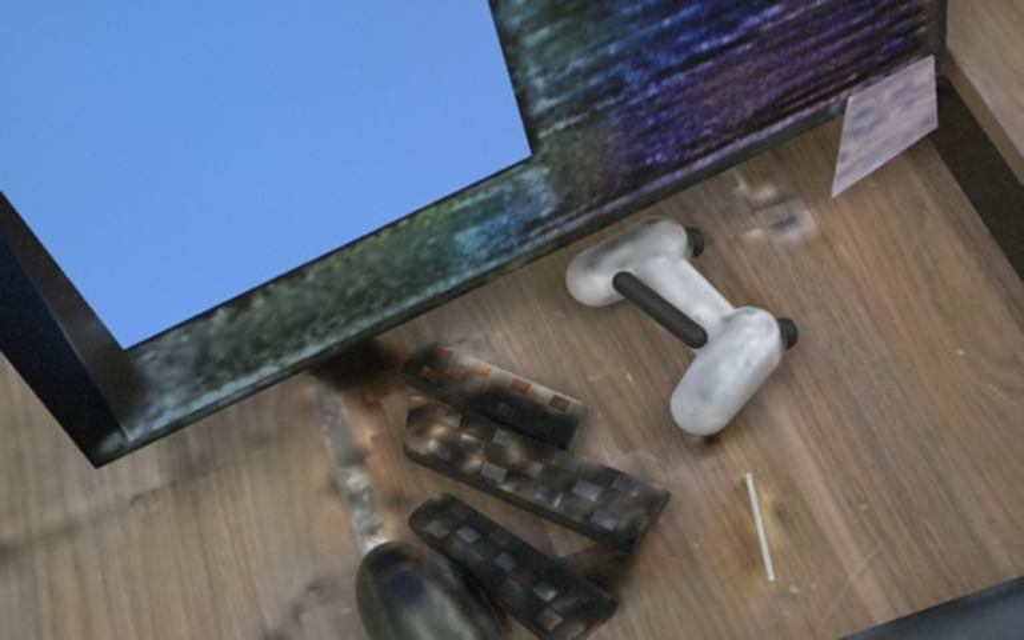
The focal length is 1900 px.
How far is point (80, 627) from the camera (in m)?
1.164
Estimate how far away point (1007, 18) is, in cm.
129.8
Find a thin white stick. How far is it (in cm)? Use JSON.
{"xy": [768, 566], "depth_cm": 115.0}
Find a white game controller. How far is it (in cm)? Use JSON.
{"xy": [643, 258], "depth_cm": 124.1}
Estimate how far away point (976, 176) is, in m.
2.316
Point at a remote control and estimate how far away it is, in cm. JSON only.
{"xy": [583, 604], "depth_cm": 113.0}
